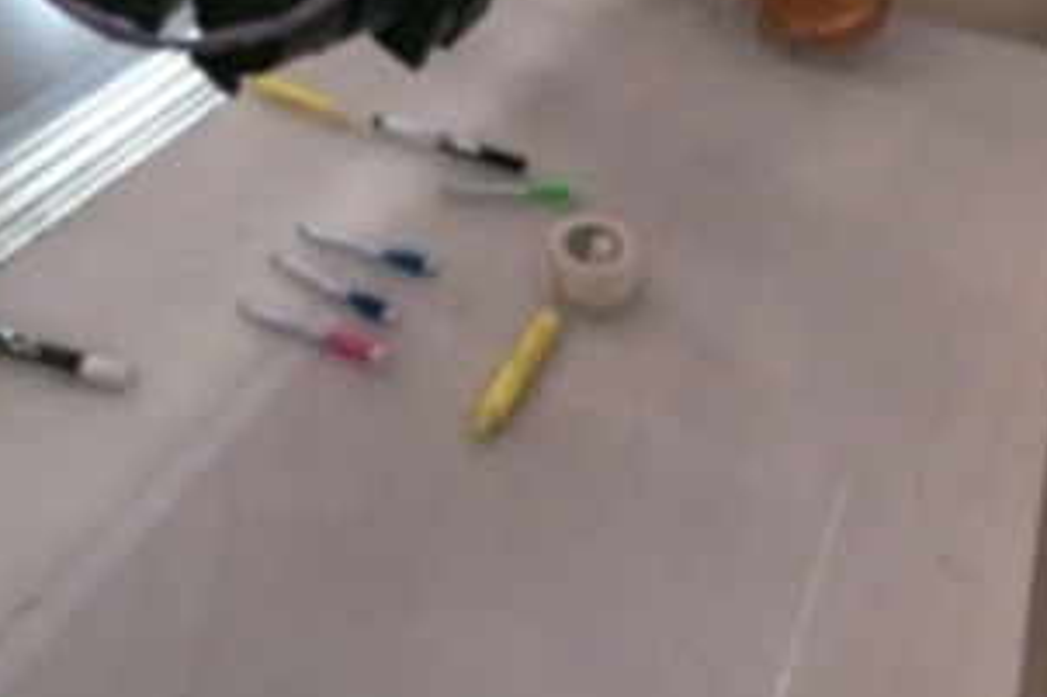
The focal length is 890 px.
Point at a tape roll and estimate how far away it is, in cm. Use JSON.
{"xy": [584, 286], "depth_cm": 63.3}
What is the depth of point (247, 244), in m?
0.702
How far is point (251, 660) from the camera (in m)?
0.470
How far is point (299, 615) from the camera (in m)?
0.488
